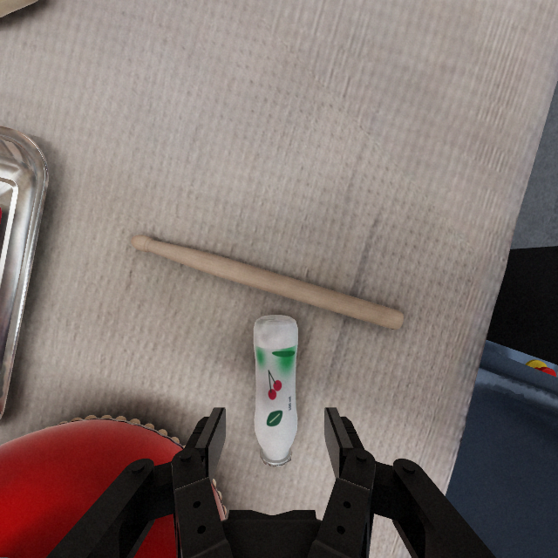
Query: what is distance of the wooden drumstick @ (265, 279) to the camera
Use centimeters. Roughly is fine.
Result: Around 20 cm.
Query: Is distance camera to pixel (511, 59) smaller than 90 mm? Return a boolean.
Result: False
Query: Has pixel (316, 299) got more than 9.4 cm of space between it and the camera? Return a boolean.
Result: True
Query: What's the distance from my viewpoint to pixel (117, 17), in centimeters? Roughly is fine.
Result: 21 cm from the camera.
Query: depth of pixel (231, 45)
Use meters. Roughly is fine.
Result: About 0.21 m from the camera.
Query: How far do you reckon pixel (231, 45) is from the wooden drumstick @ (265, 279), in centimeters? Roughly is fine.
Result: ~20 cm
